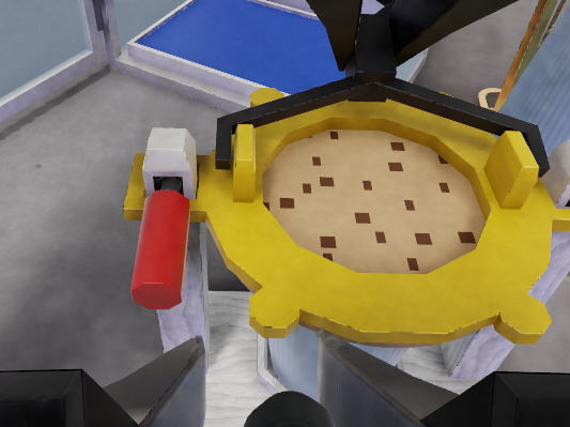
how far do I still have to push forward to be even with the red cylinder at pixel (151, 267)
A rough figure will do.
~0.02 meters.
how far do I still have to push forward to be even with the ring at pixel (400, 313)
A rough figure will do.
~0.02 meters.
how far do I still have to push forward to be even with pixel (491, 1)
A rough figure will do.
~0.04 meters.
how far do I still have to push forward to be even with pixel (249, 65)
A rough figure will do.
~0.33 meters.
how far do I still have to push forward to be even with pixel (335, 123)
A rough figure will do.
~0.10 meters.
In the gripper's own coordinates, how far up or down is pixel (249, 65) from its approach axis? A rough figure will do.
0.09 meters up.
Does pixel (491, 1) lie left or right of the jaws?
Right.
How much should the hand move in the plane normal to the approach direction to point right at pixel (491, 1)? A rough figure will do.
0.06 meters right and 0.09 meters up.
